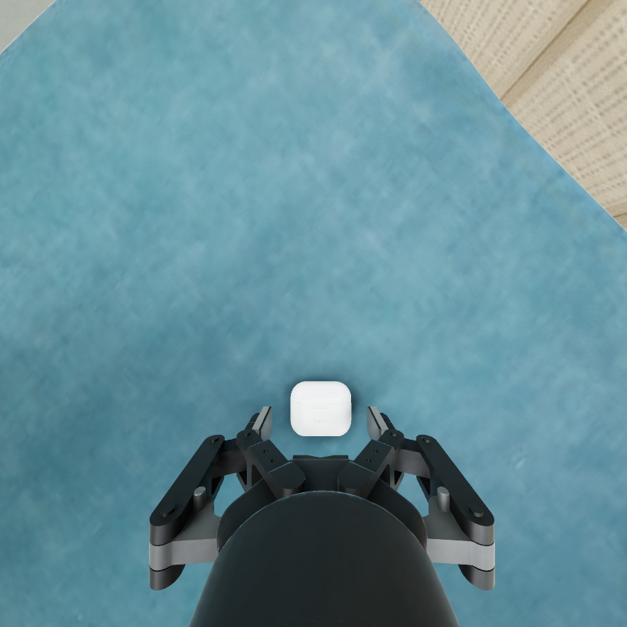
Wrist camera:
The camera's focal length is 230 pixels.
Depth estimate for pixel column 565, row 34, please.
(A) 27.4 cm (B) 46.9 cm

(B)

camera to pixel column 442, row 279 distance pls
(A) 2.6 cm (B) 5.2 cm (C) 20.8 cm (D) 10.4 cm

(C)

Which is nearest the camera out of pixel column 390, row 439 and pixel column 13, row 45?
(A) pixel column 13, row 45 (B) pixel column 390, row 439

(B)

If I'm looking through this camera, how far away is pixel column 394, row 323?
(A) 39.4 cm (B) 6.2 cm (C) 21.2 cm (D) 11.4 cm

(C)

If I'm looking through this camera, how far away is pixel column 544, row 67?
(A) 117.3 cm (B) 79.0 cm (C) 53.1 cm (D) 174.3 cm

(C)

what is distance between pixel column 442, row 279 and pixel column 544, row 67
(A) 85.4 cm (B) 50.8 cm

(A)

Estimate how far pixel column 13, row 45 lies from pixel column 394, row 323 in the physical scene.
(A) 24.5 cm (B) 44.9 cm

(B)

